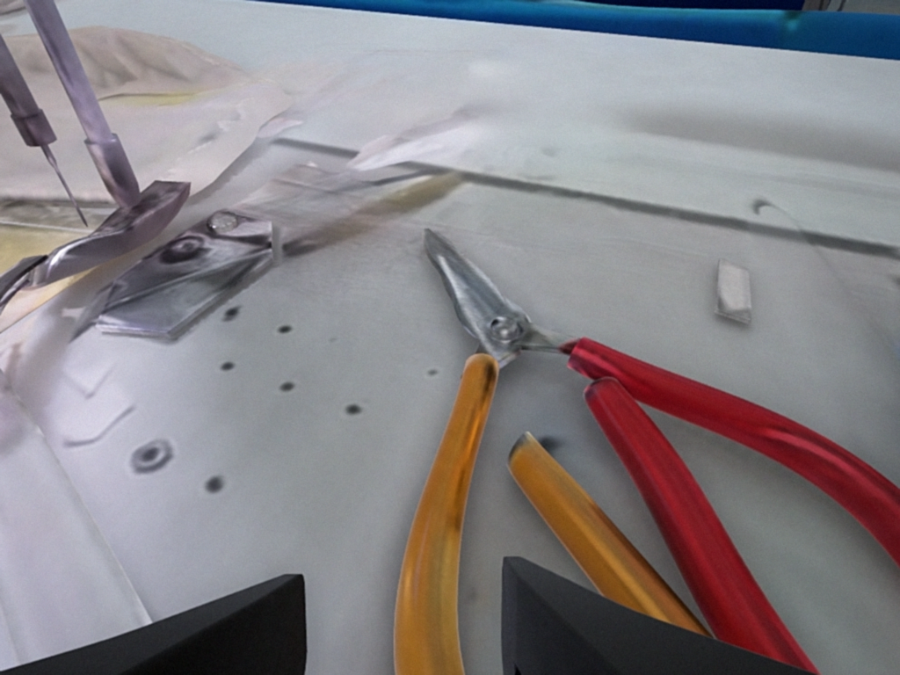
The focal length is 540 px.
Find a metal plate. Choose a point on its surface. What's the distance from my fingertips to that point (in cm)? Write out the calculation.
Where the fingertips would meet: pixel (403, 610), depth ≈ 7.7 cm
Metal plate: pixel (211, 242), depth ≈ 18.1 cm
Ahead = object depth − fingertip depth = 18.1 − 7.7 = 10.4 cm
Right of the fingertips ≈ -7.3 cm
Down from the fingertips ≈ -7.1 cm
Distance = √(ahead² + right² + down²) = √(10.4² + (-7.3)² + (-7.1)²) = 14.6 cm
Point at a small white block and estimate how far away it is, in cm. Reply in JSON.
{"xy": [733, 285], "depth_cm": 16.1}
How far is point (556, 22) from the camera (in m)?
0.57
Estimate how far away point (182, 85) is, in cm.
28.6
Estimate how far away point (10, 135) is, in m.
0.22
